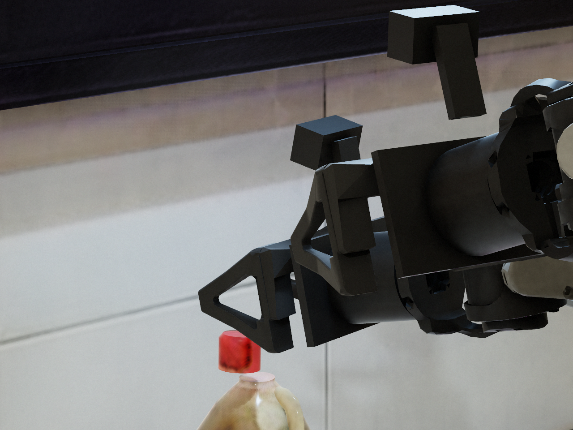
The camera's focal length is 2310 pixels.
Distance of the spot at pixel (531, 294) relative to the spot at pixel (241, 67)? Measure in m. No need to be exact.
About 0.3 metres
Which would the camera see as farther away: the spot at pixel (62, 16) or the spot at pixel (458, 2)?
The spot at pixel (458, 2)
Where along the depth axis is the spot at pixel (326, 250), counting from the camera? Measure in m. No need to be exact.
About 1.5 metres
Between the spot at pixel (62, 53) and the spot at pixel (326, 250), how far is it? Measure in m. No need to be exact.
About 0.2 metres
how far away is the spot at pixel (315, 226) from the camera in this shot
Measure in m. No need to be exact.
About 1.2 metres
